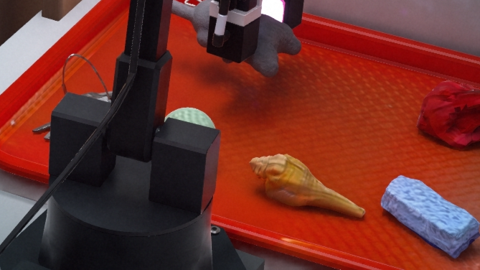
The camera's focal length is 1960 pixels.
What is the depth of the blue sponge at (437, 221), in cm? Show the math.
Physical size ≈ 7.0 cm
Edges: (386, 187), (471, 243)
Size in pixels = √((471 − 386)² + (243 − 187)²) = 102 px
Depth = focal length × physical size ÷ size in pixels = 1960 × 7.0 ÷ 102 = 134.5 cm
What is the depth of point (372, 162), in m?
1.41
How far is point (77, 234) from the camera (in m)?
1.18
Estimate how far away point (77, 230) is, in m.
1.18
